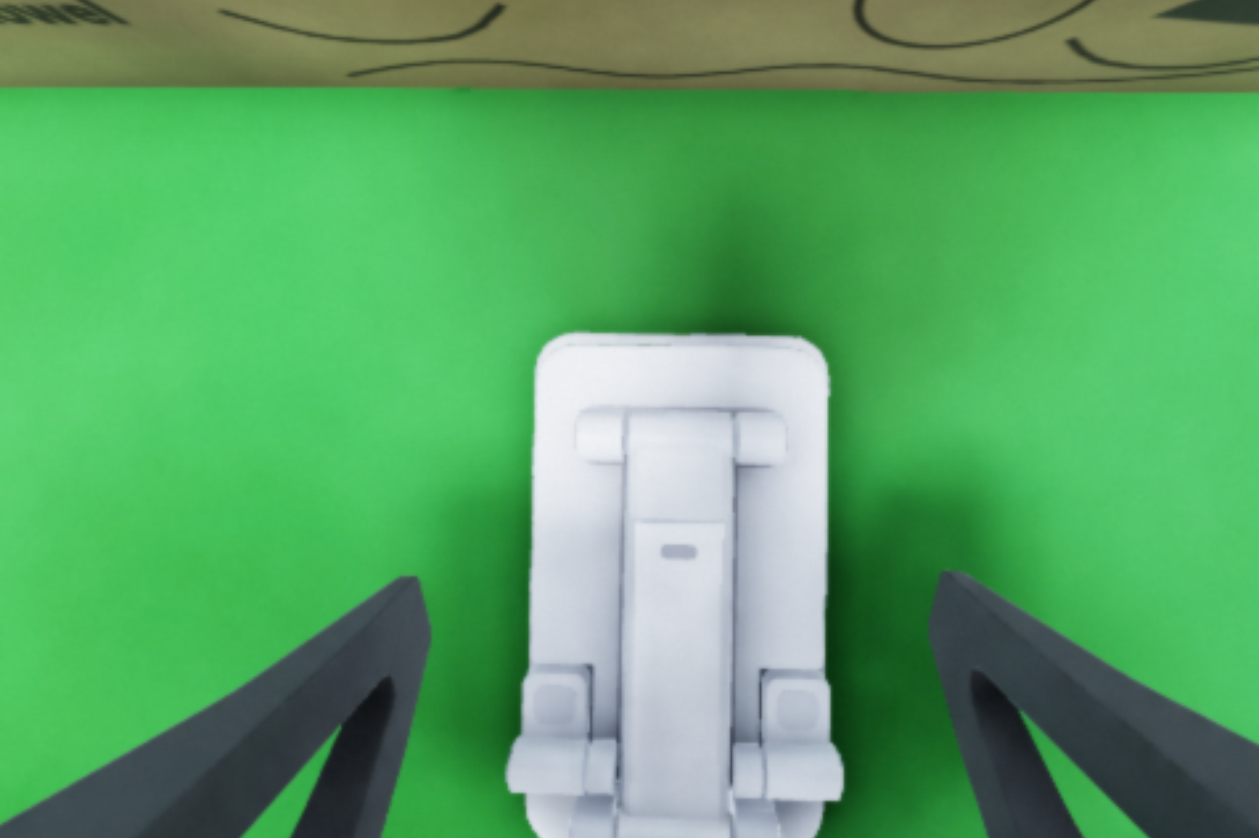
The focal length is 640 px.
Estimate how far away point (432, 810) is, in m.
0.150
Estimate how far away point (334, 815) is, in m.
0.084
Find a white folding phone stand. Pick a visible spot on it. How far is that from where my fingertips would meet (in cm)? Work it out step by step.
Where the fingertips would meet: at (680, 606), depth ≈ 10.7 cm
White folding phone stand: at (689, 522), depth ≈ 13.4 cm
Ahead = object depth - fingertip depth = 13.4 - 10.7 = 2.7 cm
Right of the fingertips ≈ 0.2 cm
Down from the fingertips ≈ -0.8 cm
Straight-line distance = sqrt(ahead^2 + right^2 + down^2) = sqrt(2.7^2 + 0.2^2 + (-0.8)^2) = 2.8 cm
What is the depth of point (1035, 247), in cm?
15.2
